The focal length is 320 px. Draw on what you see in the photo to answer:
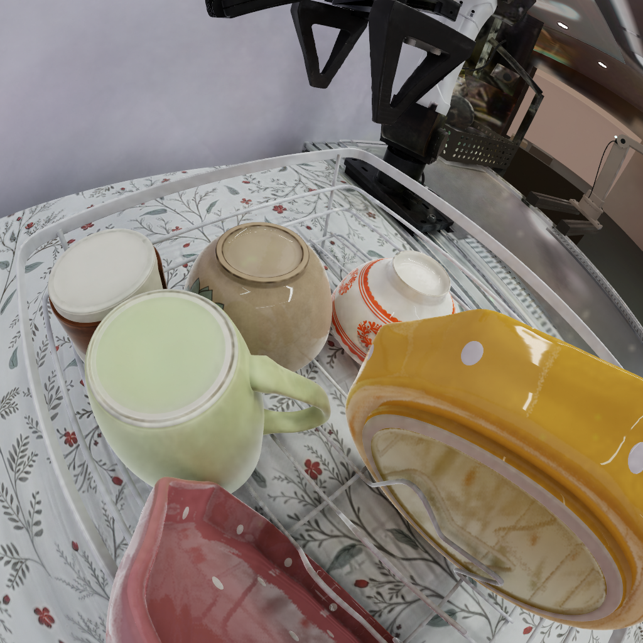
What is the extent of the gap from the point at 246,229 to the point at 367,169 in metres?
0.355

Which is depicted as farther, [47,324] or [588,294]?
[588,294]

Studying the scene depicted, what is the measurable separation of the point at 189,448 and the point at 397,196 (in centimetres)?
44.2

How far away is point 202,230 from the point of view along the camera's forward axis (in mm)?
338

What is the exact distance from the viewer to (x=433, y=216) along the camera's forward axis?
1.375 feet

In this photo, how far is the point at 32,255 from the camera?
263mm

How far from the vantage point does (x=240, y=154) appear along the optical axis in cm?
52.5

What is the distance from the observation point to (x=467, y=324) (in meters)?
0.081

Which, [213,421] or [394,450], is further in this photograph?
[394,450]

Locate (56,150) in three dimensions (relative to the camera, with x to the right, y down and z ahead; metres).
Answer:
(-0.413, -0.267, 0.327)

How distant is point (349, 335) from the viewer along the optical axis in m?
0.234

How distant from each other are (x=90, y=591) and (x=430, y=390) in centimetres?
24.0

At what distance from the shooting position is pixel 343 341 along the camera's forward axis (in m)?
0.240

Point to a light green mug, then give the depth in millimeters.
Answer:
[146,368], 95 millimeters

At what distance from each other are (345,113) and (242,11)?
0.510 meters

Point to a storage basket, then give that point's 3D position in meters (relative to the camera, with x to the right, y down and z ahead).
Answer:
[461,150], at (0.346, -0.422, 0.659)

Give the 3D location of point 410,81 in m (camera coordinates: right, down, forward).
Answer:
(0.057, -0.154, 0.160)

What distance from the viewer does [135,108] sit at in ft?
1.171

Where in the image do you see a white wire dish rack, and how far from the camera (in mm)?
(64,475), 76 mm

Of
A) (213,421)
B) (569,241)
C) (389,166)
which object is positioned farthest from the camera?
(569,241)
